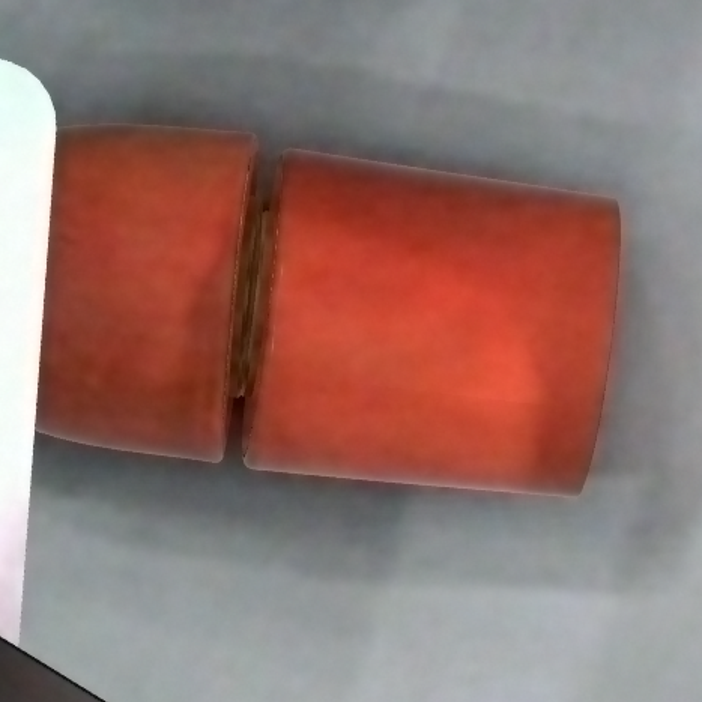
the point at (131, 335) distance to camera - 65 centimetres.
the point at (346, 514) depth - 69 centimetres.
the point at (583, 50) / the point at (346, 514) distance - 6 centimetres.
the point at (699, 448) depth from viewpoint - 69 centimetres.
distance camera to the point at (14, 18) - 69 centimetres.
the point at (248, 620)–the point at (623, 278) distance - 6 centimetres.
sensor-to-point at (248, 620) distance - 69 centimetres.
